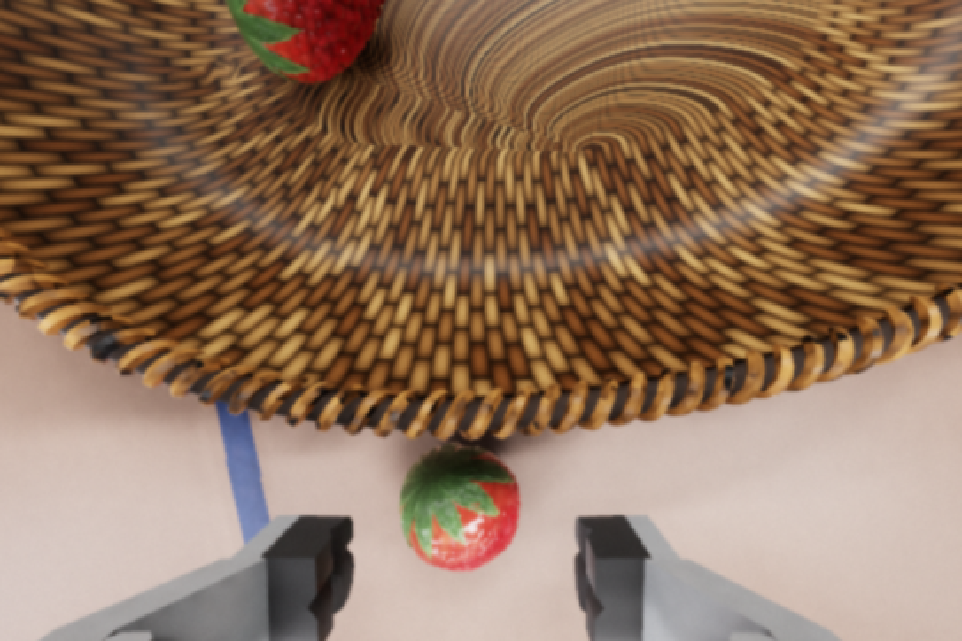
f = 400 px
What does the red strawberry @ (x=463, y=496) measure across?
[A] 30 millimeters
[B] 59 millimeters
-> A
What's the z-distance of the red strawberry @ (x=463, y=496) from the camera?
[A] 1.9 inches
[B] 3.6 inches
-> B
